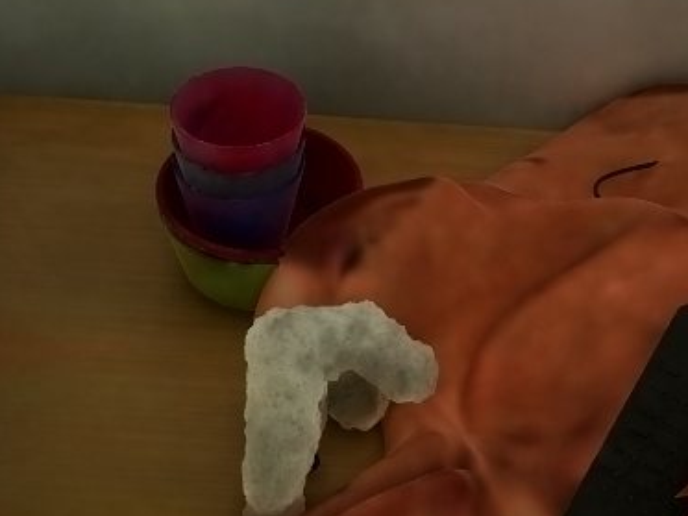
Compute the depth of the grey-blue cup @ (x=228, y=187) in camera coordinates. [inches]
27.4
how far away is the bowl @ (x=204, y=270) from the camera in this shot
[inches]
28.4
depth of point (x=352, y=63)
[inches]
34.4
Estimate how far from the lens point (x=202, y=350) is. [inches]
28.4
